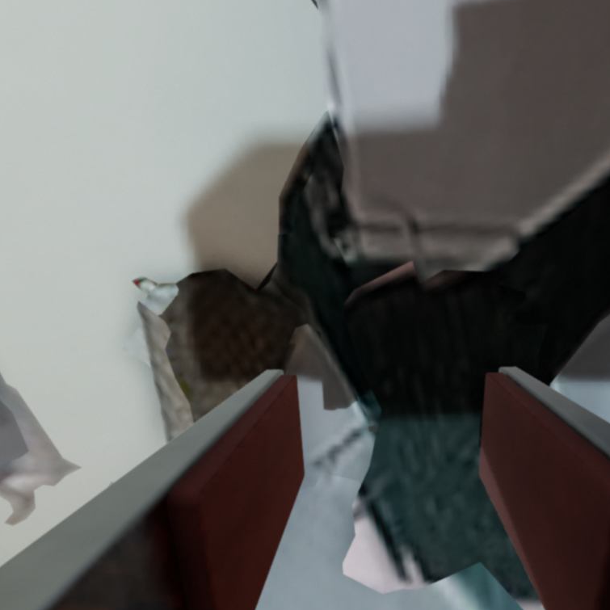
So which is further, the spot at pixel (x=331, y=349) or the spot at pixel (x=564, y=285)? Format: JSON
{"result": "spot at pixel (x=331, y=349)"}
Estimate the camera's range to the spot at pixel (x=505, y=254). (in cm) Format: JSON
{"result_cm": 7.0}
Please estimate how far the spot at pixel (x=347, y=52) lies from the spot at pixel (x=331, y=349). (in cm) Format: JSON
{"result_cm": 6.6}
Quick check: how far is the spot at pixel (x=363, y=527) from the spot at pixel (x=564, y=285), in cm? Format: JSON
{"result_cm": 7.3}
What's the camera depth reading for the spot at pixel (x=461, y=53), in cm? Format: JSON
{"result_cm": 7.2}
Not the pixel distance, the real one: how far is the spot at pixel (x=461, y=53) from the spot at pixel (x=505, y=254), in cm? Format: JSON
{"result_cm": 3.7}
